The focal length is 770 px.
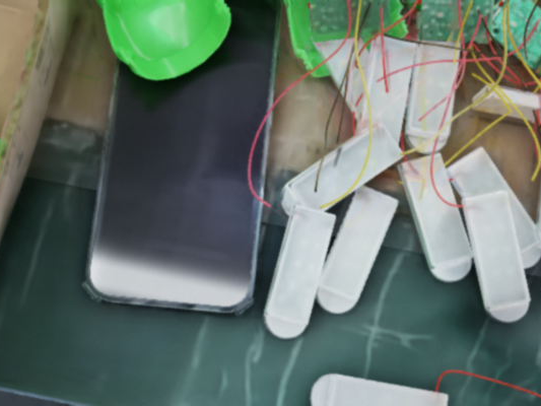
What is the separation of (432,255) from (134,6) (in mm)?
177

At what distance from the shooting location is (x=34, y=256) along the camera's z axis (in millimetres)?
351

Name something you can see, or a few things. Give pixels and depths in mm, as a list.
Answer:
- white plastic casing [362,243]: 350 mm
- circuit board [367,21]: 349 mm

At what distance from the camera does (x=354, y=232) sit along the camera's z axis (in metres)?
0.350

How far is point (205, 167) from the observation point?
0.349 m

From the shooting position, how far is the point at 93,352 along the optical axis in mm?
342

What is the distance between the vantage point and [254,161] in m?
0.350

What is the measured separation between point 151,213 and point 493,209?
6.01 inches

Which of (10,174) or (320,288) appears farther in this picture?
(320,288)

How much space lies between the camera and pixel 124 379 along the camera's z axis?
0.340 metres

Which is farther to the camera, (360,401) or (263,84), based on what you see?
(263,84)

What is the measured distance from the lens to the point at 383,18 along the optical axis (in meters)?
0.348

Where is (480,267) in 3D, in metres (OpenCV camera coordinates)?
(0.094, 0.029, 0.347)

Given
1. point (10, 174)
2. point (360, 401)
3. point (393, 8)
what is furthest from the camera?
point (393, 8)

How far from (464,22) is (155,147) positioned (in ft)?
0.499

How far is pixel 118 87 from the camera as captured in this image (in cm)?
35.5

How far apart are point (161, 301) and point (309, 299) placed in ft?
0.211

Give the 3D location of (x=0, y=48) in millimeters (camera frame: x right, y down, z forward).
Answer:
(-124, -71, 357)
